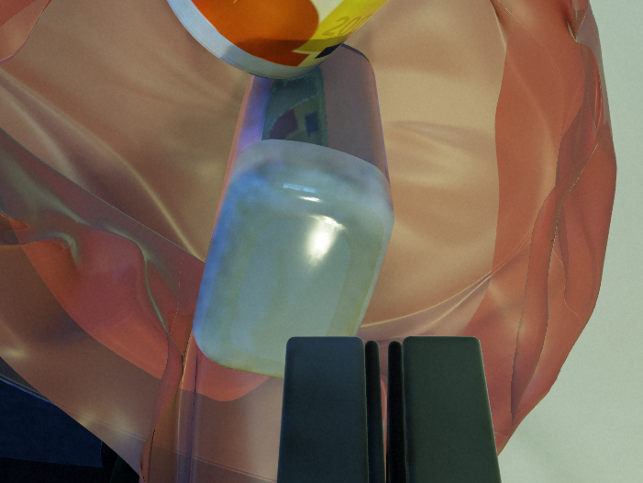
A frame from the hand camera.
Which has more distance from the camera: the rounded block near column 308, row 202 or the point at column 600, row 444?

the point at column 600, row 444

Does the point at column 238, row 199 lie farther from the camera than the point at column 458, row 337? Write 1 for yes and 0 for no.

1

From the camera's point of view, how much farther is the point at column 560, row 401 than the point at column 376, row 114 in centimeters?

11.1 cm

